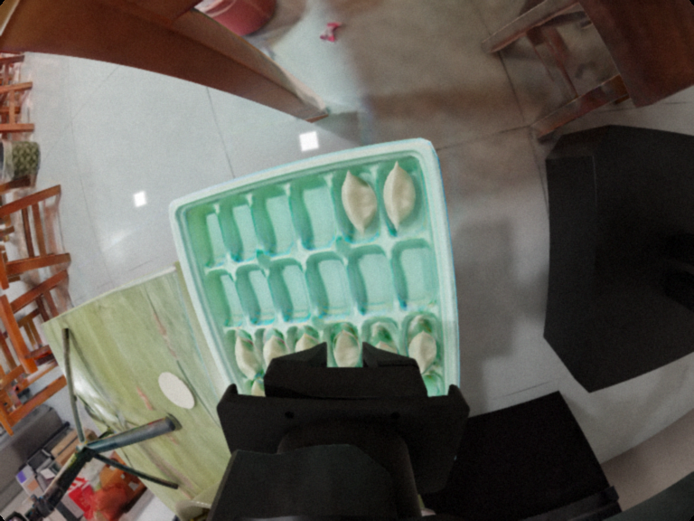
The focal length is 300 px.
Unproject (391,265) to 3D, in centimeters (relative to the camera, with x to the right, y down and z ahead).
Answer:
(3.6, 0.4, 23.4)

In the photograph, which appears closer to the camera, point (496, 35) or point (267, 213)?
point (267, 213)

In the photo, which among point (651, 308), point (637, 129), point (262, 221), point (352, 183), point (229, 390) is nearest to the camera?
point (229, 390)

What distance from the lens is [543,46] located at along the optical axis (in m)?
0.390

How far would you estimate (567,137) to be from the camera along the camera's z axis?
52.1 cm

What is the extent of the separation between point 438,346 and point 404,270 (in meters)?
0.079

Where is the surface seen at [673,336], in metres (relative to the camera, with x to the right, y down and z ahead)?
(0.865, 0.202, 0.417)

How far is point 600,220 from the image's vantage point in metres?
0.410

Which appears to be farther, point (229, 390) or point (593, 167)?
point (593, 167)

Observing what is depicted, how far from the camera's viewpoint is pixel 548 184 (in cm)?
58.8

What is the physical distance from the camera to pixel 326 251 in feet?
0.786

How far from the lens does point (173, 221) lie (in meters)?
0.236

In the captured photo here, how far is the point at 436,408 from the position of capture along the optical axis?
101 mm

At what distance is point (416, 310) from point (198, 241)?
0.211m

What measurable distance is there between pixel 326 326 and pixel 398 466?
0.600 ft

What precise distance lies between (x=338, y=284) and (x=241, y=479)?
0.197 metres

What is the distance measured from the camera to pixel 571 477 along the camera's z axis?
1.532 ft
